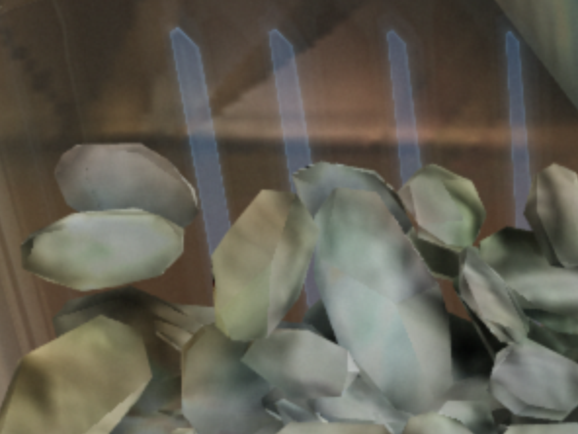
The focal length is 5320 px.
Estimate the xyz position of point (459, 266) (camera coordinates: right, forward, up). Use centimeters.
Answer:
(1.7, 52.2, -0.5)

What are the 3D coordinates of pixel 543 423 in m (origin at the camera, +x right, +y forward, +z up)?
(0.025, 0.515, -0.020)

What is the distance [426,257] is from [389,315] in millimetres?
17

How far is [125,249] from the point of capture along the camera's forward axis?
519 millimetres

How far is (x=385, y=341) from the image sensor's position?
1.700 ft

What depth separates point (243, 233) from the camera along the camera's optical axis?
0.510 metres

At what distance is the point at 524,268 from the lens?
0.522m

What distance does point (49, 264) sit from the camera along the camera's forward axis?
0.523m

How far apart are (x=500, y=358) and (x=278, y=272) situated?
0.90 inches

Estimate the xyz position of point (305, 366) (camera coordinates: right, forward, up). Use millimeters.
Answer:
(2, 510, -14)

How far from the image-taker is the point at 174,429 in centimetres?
52.5

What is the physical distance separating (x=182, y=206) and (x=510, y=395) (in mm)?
46

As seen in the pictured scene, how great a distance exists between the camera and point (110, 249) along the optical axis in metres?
0.519

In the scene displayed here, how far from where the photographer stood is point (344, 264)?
518mm

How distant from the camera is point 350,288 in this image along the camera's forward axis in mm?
518
